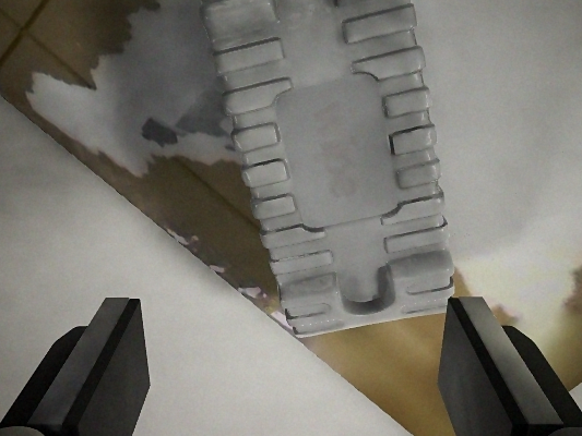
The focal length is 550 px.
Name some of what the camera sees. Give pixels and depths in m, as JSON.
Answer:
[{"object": "grey whiteboard eraser", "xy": [334, 173], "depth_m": 0.152}]

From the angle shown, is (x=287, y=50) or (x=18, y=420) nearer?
(x=18, y=420)

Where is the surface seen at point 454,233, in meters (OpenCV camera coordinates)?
(0.065, 0.006, 0.216)

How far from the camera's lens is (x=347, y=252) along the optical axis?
165 millimetres

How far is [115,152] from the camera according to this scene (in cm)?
20.5

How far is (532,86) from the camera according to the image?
19.5 centimetres

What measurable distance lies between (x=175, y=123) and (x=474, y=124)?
0.361 ft

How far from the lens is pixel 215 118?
200 millimetres

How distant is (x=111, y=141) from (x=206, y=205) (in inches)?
1.67

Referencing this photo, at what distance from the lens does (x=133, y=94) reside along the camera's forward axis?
0.647 ft

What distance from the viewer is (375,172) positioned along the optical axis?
0.152 metres

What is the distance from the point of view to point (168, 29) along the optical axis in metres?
0.189

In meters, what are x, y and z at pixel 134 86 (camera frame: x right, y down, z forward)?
(-0.056, -0.047, 0.196)

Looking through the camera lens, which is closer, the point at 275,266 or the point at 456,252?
the point at 275,266

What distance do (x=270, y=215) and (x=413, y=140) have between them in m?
0.045

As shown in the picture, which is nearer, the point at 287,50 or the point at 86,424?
the point at 86,424

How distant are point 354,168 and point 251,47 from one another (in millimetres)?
43

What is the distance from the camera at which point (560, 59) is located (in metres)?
0.191
